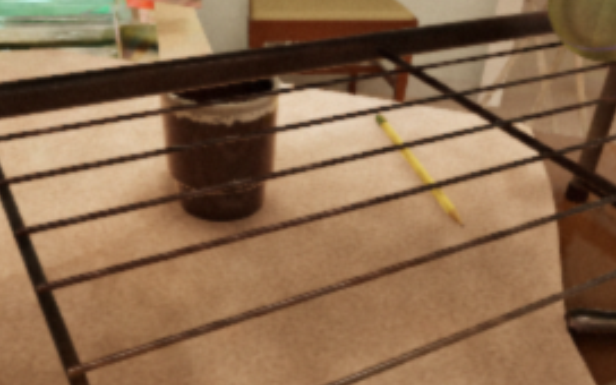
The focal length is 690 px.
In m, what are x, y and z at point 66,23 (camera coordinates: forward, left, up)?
(0.728, 0.245, 0.169)

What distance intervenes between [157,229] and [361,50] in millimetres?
184

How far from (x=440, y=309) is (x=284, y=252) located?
10.4 cm

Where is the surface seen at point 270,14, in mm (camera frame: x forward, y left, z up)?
(1946, 99, 481)

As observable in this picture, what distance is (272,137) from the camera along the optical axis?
17.35 inches

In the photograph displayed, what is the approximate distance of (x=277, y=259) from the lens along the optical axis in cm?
42.1

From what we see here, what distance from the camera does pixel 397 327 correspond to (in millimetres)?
371

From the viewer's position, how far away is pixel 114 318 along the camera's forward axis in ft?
1.208

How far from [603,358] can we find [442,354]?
92mm

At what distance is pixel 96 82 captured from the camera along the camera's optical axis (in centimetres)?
28.5

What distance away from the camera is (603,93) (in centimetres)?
46.8

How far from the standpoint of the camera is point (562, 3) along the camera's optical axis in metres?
0.335

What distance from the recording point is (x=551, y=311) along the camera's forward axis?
38.6 cm

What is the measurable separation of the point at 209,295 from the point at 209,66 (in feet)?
0.460
